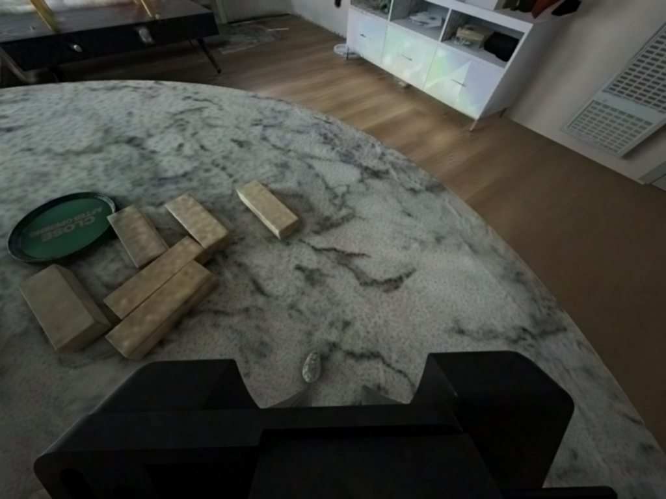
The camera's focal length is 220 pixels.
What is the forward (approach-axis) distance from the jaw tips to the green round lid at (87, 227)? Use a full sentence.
The along-axis distance from the fingertips to the green round lid at (87, 227) works out to 0.107 metres.

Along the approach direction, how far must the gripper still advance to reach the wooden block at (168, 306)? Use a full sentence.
The remaining forward travel before the fingers are even with the wooden block at (168, 306) is 0.042 metres.

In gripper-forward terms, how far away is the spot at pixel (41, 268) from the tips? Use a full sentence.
The remaining forward travel before the fingers are even with the spot at pixel (41, 268) is 0.078 metres.

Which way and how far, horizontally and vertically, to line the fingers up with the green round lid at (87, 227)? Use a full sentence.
Centering the claw on the green round lid at (87, 227) means moving it 0.240 metres to the left and 0.083 metres up.

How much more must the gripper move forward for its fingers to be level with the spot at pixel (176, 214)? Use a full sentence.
In the pointing direction, the distance still to close between the jaws and the spot at pixel (176, 214) is 0.110 metres.

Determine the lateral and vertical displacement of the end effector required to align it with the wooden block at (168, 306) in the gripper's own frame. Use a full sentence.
To point right at the wooden block at (168, 306), I need to shift 0.127 metres to the left and 0.036 metres up.

